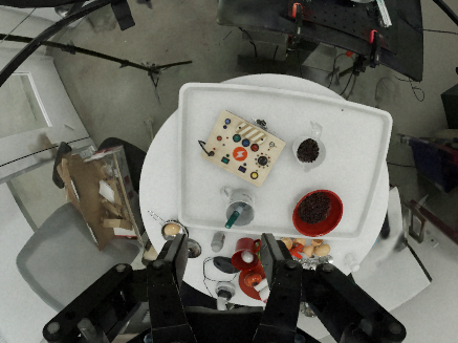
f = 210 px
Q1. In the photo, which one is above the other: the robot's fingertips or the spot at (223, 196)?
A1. The spot at (223, 196)

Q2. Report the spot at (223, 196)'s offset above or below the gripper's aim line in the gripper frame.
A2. 0.09 meters down

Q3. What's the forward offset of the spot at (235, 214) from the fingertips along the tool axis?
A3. Around 0.41 meters

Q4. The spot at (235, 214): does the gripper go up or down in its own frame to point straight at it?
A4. Down

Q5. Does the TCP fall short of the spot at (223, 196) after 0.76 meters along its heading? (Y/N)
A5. N

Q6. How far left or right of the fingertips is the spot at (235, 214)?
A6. 0.03 meters right

